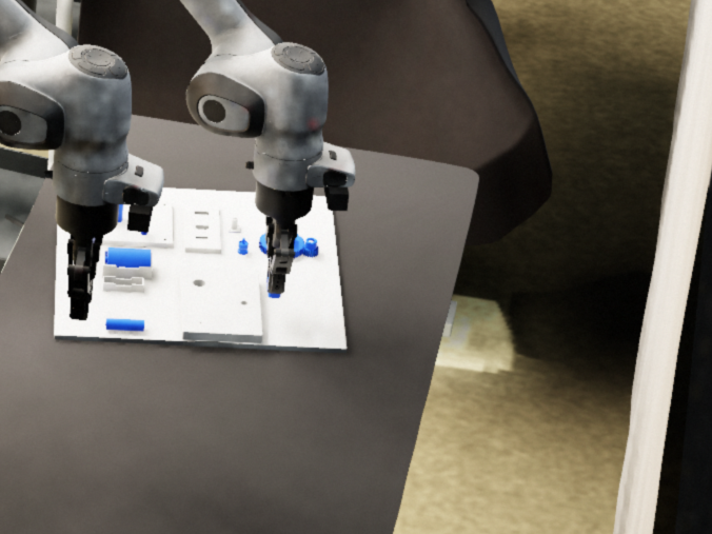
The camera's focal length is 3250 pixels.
Is distance camera to the thick blue cylinder at <144, 255> smaller than 900 centimeters? Reply YES or NO. YES
Is distance camera to the spot at <513, 106> smaller than 300 centimeters? Reply YES or NO. NO
Is distance camera to the spot at <498, 189> smaller than 1000 centimeters? Reply YES or NO. YES
Is distance camera to the spot at <412, 415> smaller than 250 centimeters? Reply YES or NO. NO
Is distance camera to the spot at <525, 120> smaller than 400 centimeters? Reply YES or NO. NO
Is distance camera to the spot at <291, 367> smaller than 700 centimeters? Reply YES or NO. YES
Figure out the depth difference between the spot at <612, 383> and the closer spot at <357, 383>
Measure in cm. No need to be exact. 146 centimeters
What is the Euclidean distance between the thick blue cylinder at <144, 255> and the spot at <412, 415> in cm? No need to be exact. 45 centimeters
